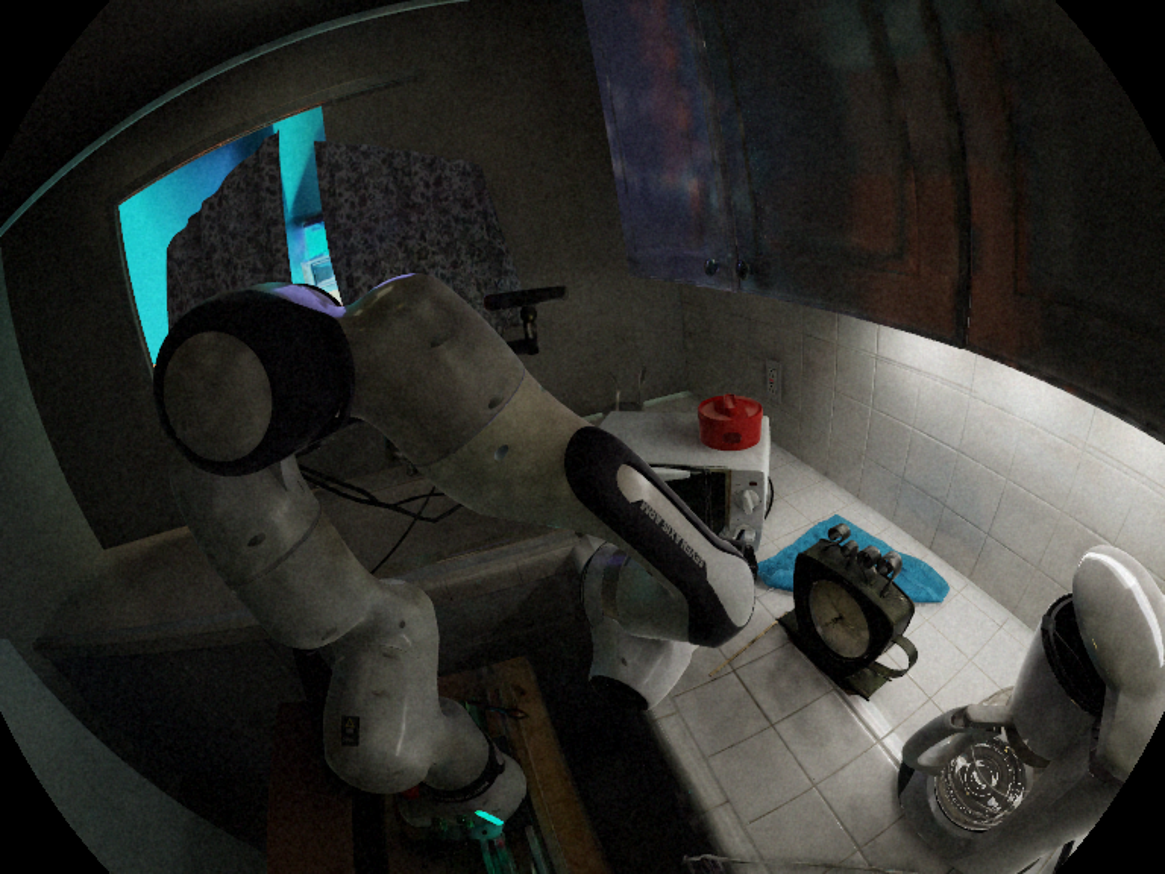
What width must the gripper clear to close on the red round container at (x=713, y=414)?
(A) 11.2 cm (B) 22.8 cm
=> (A)
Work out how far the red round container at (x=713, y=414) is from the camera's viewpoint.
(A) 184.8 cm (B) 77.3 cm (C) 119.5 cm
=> (B)
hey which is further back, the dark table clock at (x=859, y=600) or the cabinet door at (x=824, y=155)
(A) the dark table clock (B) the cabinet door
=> (A)
